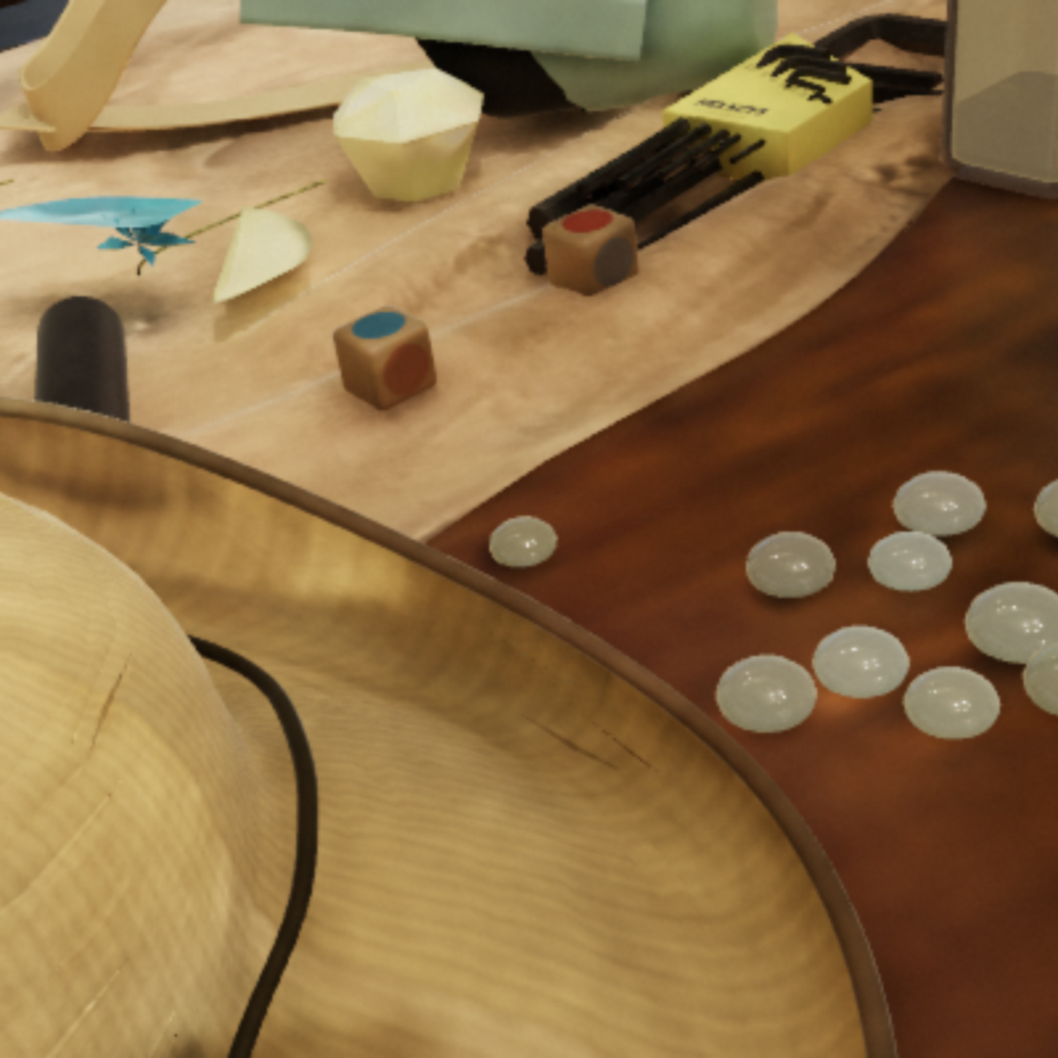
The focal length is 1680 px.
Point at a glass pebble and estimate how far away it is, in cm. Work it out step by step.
Location: (890, 569)
Endpoints: (867, 560), (951, 560)
Apparent span = 951 - 867 = 84 px
Physical span ~ 1.7 cm
Distance = focal length * physical span / apparent span = 1680 * 1.7 / 84 = 34.0 cm
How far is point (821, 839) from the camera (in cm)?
30.5
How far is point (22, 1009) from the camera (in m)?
0.179
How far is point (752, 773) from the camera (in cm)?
28.3
